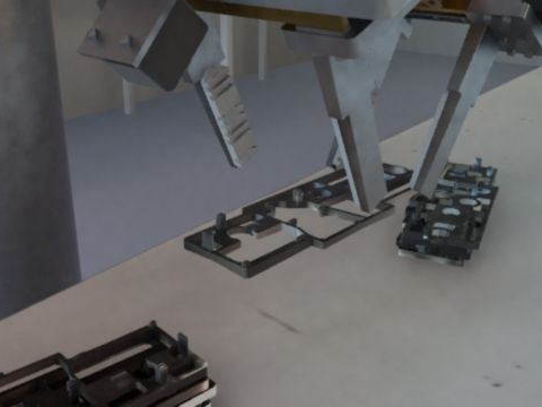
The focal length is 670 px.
| deeper of point <6, 270> and point <294, 5> | point <6, 270> |
| Euclidean point <217, 61>–point <294, 5> (mm) | 93 |
| camera range gap point <57, 158> over point <78, 399> (mm) | 330 |
| point <344, 89> depth estimate (mm) | 207 |
| more distant of point <217, 61> / point <315, 17> | point <217, 61> |
